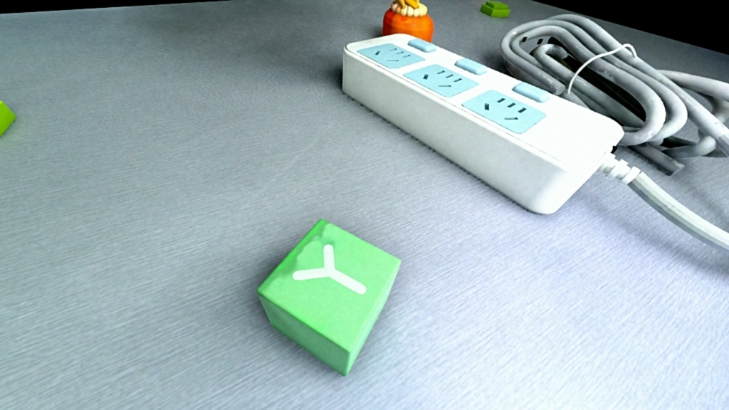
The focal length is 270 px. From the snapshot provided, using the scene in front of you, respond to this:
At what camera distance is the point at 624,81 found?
0.580ft

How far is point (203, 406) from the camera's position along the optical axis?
0.076 m

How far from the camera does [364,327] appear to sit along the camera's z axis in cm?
6.7

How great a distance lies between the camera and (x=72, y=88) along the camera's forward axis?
175mm

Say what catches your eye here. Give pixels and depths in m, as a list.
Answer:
- green cube (300, 300): 0.069 m
- grey power strip cable (694, 223): 0.117 m
- coiled power strip cable (642, 100): 0.166 m
- white power strip (543, 155): 0.122 m
- lime green brick (493, 9): 0.412 m

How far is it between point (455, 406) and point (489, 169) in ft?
0.356

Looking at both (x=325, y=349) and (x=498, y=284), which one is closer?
(x=325, y=349)

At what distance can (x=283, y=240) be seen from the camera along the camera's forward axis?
11.4 centimetres

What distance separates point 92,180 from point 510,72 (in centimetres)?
32.4

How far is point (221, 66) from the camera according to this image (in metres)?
0.217

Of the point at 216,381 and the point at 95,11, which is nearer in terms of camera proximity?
the point at 216,381

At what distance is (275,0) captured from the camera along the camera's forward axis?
14.35 inches

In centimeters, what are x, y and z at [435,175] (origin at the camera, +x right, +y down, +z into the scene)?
(4.0, -1.6, 15.2)

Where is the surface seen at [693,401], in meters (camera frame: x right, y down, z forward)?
(0.107, 0.064, 0.088)

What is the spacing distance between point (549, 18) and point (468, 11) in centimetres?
22.0

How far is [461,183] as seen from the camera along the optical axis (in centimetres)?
15.0

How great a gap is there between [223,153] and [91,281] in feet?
0.255

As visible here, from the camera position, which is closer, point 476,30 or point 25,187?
point 25,187
